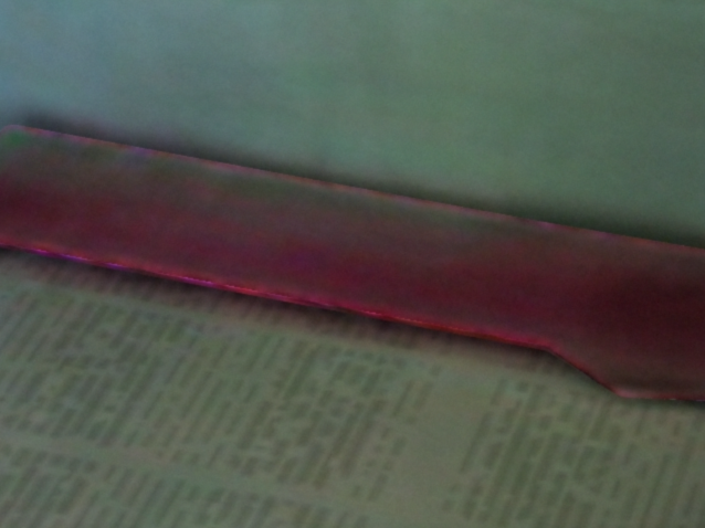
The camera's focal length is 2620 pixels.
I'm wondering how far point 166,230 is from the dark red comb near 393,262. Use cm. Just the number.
5.0

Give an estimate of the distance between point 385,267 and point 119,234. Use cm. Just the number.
5.8

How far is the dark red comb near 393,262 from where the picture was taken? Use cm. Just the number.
54.7

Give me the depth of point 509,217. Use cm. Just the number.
55.3

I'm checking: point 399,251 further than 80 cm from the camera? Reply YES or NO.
NO

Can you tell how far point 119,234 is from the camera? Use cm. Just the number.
55.9

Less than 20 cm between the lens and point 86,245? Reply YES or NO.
NO

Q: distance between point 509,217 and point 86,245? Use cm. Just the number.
9.0

